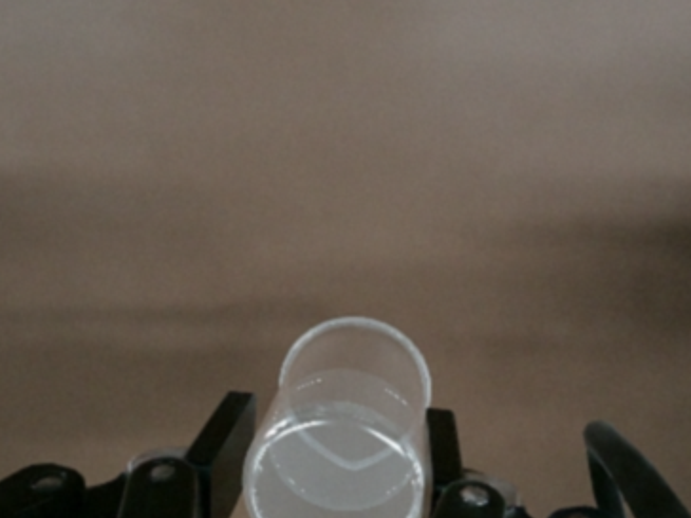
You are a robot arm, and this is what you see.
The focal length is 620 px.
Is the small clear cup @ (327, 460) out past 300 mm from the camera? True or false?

false

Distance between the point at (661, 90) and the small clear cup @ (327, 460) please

~192 mm

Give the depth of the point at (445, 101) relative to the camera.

~233 mm

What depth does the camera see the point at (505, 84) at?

~231 mm

